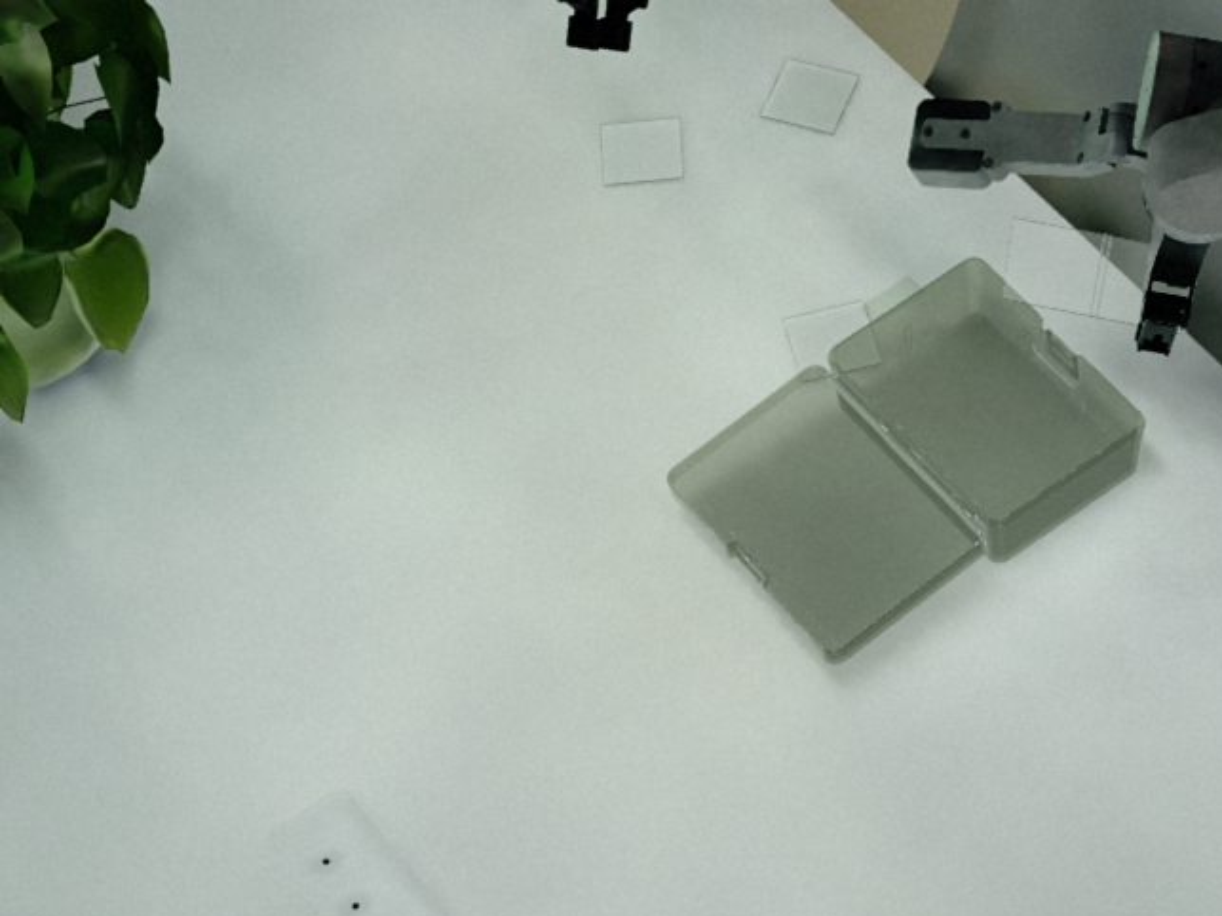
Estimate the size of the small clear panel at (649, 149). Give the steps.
Actual size ~ 4.9 cm
Endpoints: (602, 154), (682, 147)
Size in the image = sqrt((682 - 602)**2 + (154 - 147)**2) = 80 px
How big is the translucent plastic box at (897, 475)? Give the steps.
Actual size ~ 22.7 cm
Endpoints: (764, 590), (1058, 337)
Size in the image = sqrt((1058 - 764)**2 + (590 - 337)**2) = 388 px
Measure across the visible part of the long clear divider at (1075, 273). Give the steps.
Actual size ~ 4.9 cm
Endpoints: (1068, 311), (1084, 229)
Size in the image = sqrt((1084 - 1068)**2 + (311 - 229)**2) = 84 px
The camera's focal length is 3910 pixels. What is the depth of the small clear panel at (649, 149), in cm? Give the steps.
Depth = focal length * actual size / size in the image = 3910 * 4.9 / 80 = 239.5 cm
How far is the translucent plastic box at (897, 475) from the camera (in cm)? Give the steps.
Depth = focal length * actual size / size in the image = 3910 * 22.7 / 388 = 228.8 cm
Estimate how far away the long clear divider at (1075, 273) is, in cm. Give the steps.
Depth = focal length * actual size / size in the image = 3910 * 4.9 / 84 = 228.1 cm
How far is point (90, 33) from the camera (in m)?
2.17
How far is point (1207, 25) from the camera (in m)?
2.25
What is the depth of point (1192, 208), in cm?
188.6
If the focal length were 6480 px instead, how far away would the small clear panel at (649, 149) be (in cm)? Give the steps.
Depth = focal length * actual size / size in the image = 6480 * 4.9 / 80 = 396.9 cm
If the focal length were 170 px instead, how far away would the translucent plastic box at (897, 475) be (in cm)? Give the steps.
Depth = focal length * actual size / size in the image = 170 * 22.7 / 388 = 9.9 cm
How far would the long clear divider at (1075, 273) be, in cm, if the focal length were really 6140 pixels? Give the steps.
Depth = focal length * actual size / size in the image = 6140 * 4.9 / 84 = 358.2 cm
